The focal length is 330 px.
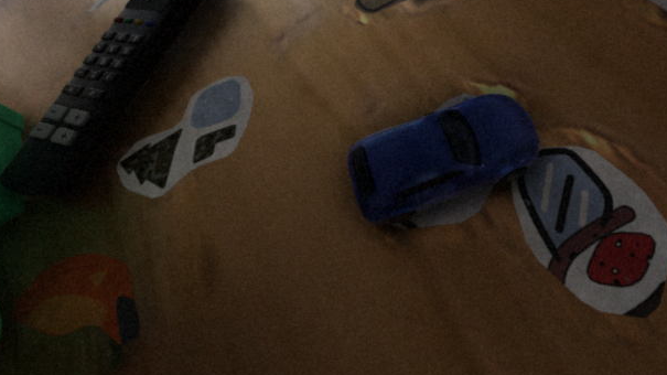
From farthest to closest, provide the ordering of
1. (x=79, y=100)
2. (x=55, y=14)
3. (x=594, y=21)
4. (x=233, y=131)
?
1. (x=55, y=14)
2. (x=79, y=100)
3. (x=233, y=131)
4. (x=594, y=21)

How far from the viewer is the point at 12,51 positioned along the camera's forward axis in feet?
0.87

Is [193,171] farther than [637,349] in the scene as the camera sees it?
Yes

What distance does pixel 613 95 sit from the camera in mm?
100

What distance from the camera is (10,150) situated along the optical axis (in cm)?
21.2

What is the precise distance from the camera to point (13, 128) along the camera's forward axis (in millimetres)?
221

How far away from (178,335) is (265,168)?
67 mm

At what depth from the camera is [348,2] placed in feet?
0.55

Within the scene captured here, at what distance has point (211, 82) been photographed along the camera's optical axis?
18.5 centimetres

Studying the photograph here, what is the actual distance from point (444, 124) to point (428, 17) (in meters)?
0.07

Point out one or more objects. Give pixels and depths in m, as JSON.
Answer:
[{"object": "black remote control", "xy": [149, 33], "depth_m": 0.191}, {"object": "blue car", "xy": [459, 158], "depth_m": 0.099}]

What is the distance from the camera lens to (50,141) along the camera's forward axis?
189 millimetres

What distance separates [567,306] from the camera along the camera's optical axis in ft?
0.30

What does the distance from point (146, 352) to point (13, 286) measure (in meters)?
0.08

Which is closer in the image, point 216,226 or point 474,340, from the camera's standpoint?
point 474,340

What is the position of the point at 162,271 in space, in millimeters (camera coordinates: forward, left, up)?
(157, 61, -30)

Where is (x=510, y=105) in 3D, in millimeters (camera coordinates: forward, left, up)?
(102, -64, 29)

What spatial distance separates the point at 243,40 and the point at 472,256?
0.16 metres
